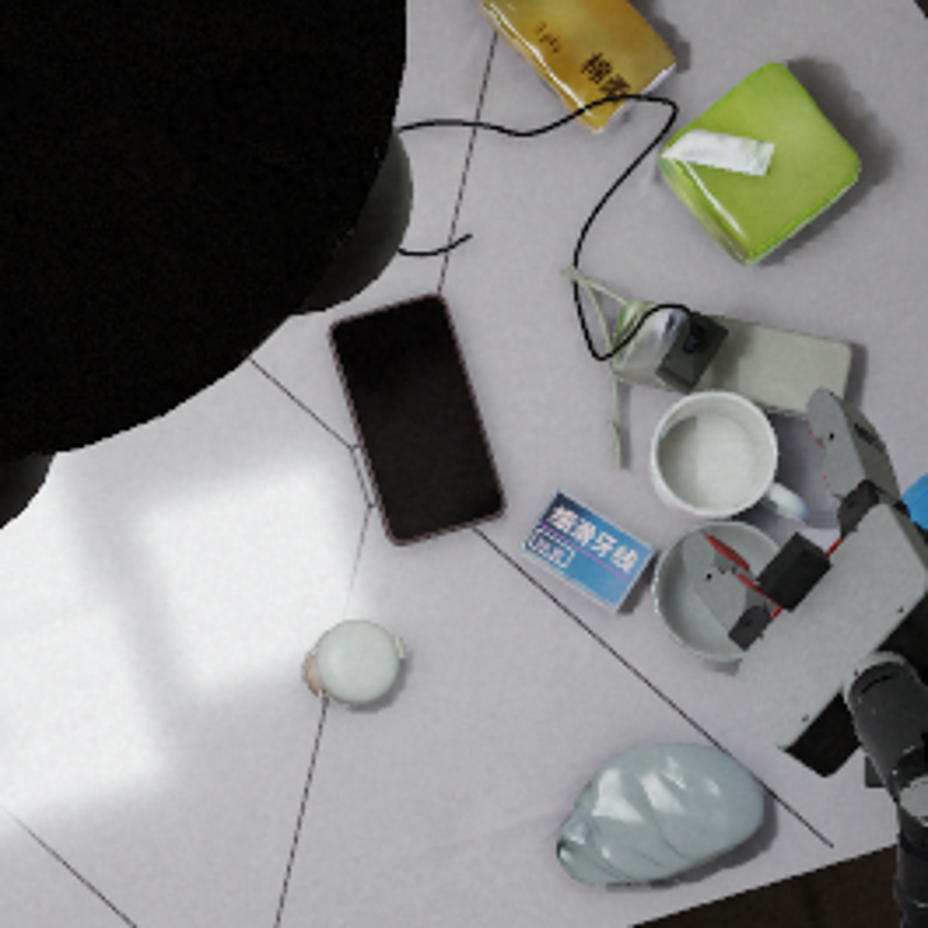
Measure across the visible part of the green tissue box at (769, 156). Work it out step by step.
True size ≈ 11.7 cm
Edge pixels: (694, 216), (822, 114)
Size in pixels = √((822 − 694)² + (216 − 114)²) = 164 px
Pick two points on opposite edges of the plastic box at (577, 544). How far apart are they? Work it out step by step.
True size ≈ 8.1 cm
Edge pixels: (536, 518), (634, 580)
Size in pixels = √((634 − 536)² + (580 − 518)²) = 116 px
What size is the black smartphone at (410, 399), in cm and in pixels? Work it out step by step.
True size ≈ 16.7 cm
Edge pixels: (382, 305), (450, 531)
Size in pixels = √((450 − 382)² + (531 − 305)²) = 236 px
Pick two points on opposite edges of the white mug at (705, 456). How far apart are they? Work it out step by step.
True size ≈ 9.1 cm
Edge pixels: (647, 456), (777, 456)
Size in pixels = 777 − 647 = 130 px
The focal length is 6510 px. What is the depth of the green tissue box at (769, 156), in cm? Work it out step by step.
Distance = focal length × true size / size in pixels = 6510 × 11.7 / 164 = 464.4 cm
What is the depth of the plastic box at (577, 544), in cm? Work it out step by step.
Distance = focal length × true size / size in pixels = 6510 × 8.1 / 116 = 454.6 cm
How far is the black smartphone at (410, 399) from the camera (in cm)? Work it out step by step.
Distance = focal length × true size / size in pixels = 6510 × 16.7 / 236 = 460.7 cm
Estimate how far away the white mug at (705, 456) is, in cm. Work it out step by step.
Distance = focal length × true size / size in pixels = 6510 × 9.1 / 130 = 455.7 cm
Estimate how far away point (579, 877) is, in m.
4.561
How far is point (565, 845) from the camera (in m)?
4.564
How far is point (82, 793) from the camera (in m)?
4.588
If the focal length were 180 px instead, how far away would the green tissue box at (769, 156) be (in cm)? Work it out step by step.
Distance = focal length × true size / size in pixels = 180 × 11.7 / 164 = 12.8 cm
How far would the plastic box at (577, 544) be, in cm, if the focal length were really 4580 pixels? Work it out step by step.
Distance = focal length × true size / size in pixels = 4580 × 8.1 / 116 = 319.8 cm
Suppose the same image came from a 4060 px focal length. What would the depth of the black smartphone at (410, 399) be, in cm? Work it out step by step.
Distance = focal length × true size / size in pixels = 4060 × 16.7 / 236 = 287.3 cm
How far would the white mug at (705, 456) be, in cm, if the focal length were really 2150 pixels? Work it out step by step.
Distance = focal length × true size / size in pixels = 2150 × 9.1 / 130 = 150.5 cm
